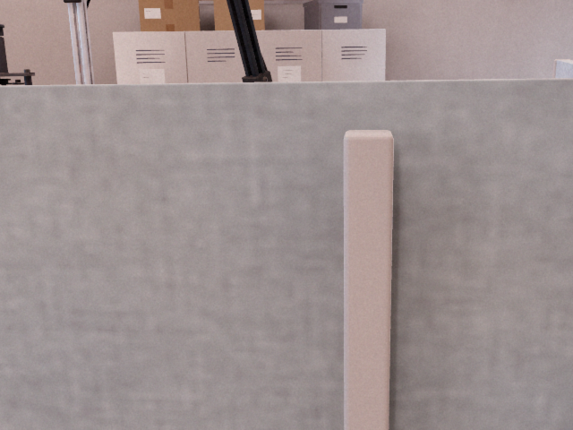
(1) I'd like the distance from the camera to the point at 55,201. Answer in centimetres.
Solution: 28.9
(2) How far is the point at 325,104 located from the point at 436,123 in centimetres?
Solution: 4.7
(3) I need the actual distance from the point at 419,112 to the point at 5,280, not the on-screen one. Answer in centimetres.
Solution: 20.8
